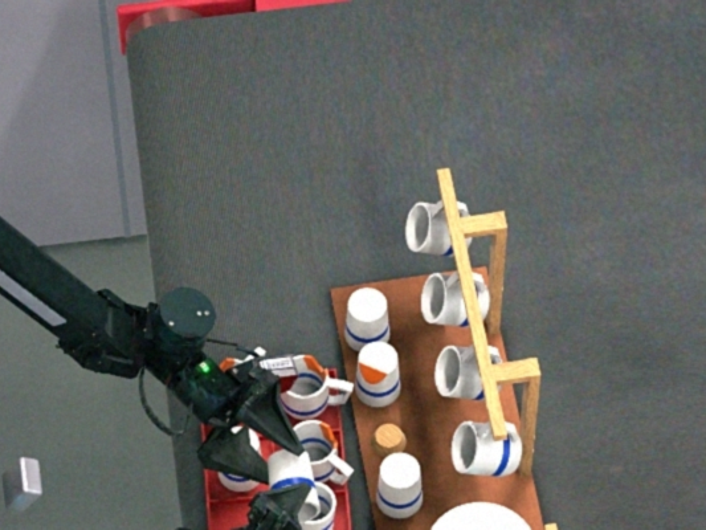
the tumbler at (x=378, y=372)-the point at (x=98, y=407) closer to camera:
tumbler at (x=378, y=372)
viewer distance to the cup at (x=473, y=451) (meters):
3.59
estimated depth of the point at (x=539, y=162) (meters):
3.95
the point at (x=588, y=57) distance from viewpoint (meters):
4.03
